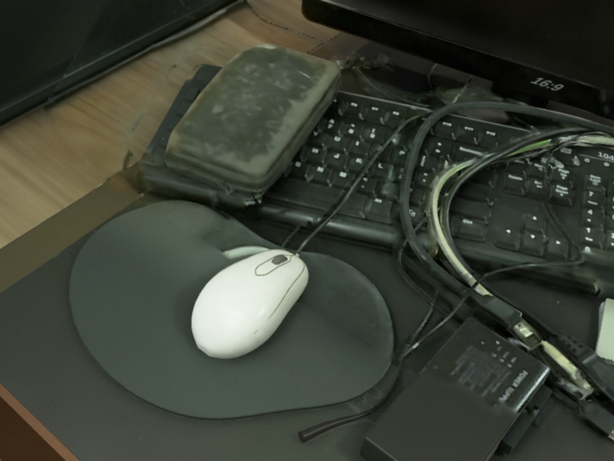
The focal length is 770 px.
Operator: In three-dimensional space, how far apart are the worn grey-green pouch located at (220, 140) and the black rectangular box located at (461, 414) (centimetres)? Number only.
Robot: 27.6
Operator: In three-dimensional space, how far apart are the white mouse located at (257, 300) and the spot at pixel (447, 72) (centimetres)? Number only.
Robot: 35.8
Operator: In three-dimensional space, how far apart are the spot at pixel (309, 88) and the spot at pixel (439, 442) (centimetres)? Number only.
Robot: 30.5
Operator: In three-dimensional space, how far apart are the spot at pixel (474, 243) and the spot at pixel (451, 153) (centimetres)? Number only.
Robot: 9.5
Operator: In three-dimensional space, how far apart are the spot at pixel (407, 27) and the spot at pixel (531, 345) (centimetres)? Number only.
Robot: 31.4
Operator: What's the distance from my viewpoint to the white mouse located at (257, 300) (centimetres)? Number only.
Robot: 51.1
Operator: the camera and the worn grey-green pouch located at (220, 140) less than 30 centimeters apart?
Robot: No
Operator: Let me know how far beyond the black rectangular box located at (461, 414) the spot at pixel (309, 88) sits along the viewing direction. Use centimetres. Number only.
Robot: 15.3
